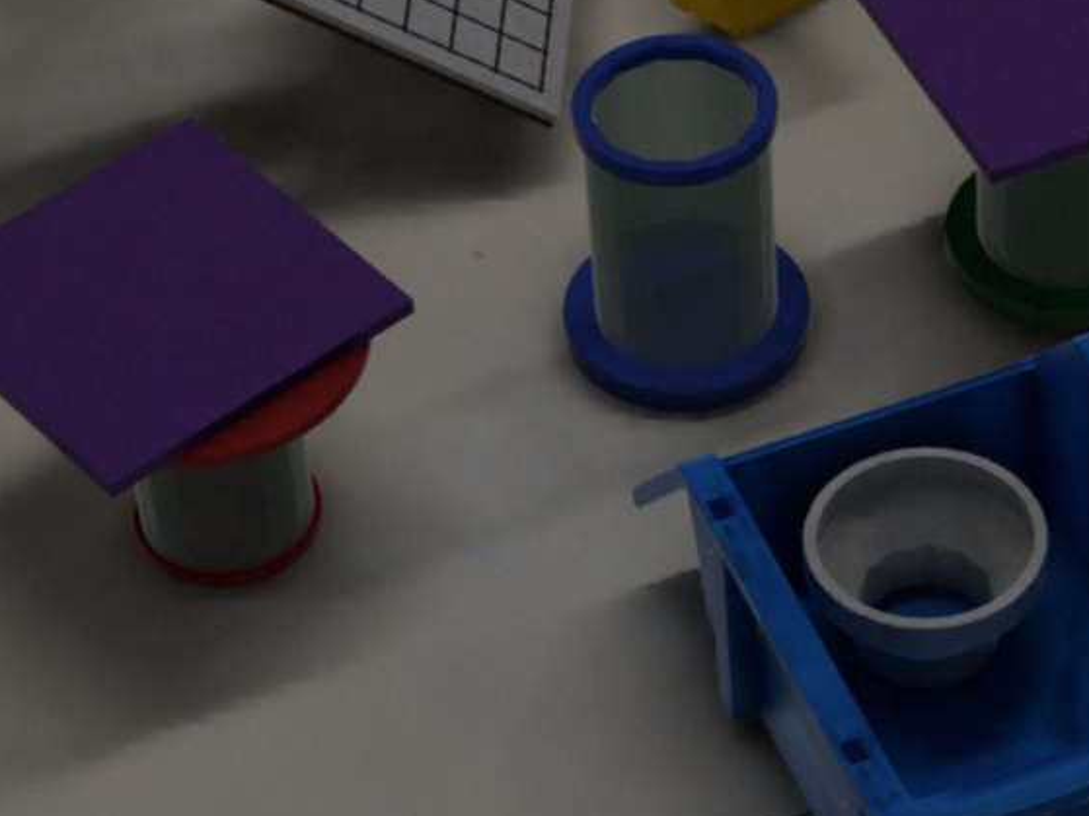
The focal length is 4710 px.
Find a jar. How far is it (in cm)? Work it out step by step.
Location: (698, 259)
Edges: (686, 33), (686, 412)
Apparent size = 412 - 33 = 379 px
Actual size ≈ 10.6 cm
Distance = focal length * actual size / apparent size = 4710 * 10.6 / 379 = 131.7 cm
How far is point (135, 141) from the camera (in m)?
1.40
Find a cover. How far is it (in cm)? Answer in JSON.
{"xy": [1021, 73], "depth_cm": 128.0}
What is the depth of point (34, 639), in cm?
125.9
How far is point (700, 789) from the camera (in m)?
1.22
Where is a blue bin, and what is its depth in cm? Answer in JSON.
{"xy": [967, 811], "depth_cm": 111.7}
